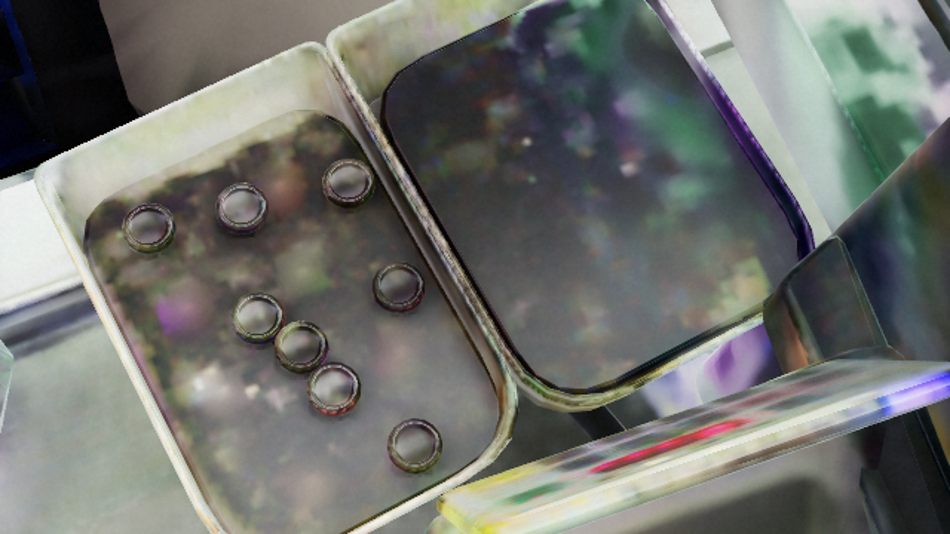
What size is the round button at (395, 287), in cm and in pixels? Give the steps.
Physical span ≈ 1.3 cm
Edge pixels: (372, 287), (424, 287)
Span in pixels = 424 - 372 = 52 px
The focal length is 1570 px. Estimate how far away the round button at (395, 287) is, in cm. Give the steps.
Depth = focal length * physical span / span in pixels = 1570 * 1.3 / 52 = 39.2 cm
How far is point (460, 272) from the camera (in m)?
0.40
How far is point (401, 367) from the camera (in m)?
0.41
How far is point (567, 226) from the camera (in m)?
0.41
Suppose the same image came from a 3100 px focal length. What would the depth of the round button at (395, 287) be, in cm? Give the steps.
Depth = focal length * physical span / span in pixels = 3100 * 1.3 / 52 = 77.5 cm
